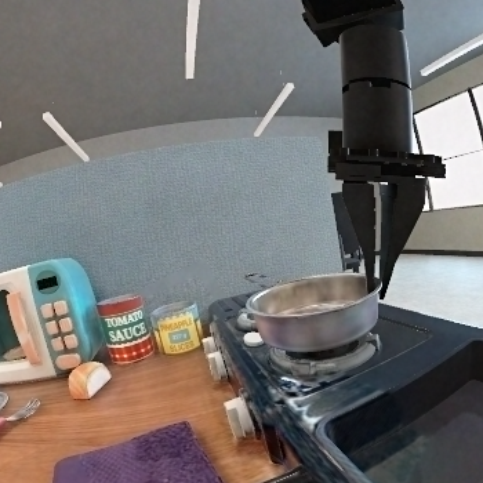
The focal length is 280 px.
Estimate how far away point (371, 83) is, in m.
0.173
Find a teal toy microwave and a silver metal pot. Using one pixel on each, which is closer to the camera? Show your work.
Teal toy microwave: at (2, 326), depth ≈ 25.7 cm
Silver metal pot: at (301, 322), depth ≈ 16.1 cm
Compare the depths: 16.1 < 25.7
Answer: silver metal pot
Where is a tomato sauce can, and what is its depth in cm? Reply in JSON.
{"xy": [124, 324], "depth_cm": 32.1}
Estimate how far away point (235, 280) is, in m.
0.490
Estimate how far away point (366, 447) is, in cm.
12.4
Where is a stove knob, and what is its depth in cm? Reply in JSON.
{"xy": [235, 411], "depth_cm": 16.5}
